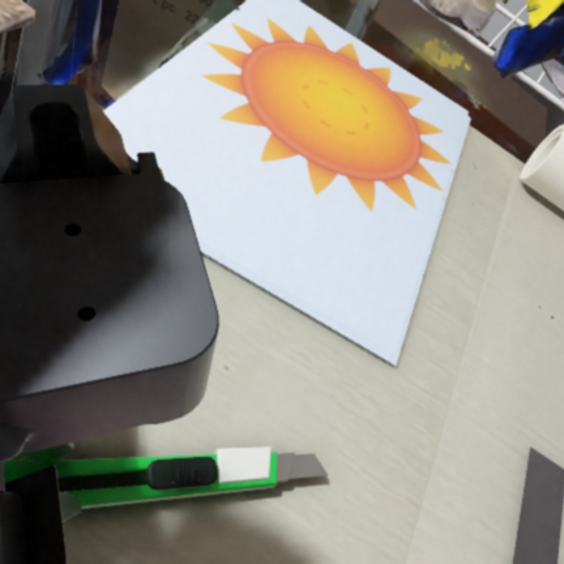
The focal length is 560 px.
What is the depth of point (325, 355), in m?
0.30
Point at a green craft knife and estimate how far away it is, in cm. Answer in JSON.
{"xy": [178, 477], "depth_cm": 22.3}
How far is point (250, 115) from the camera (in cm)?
38.3
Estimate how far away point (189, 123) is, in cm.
35.2
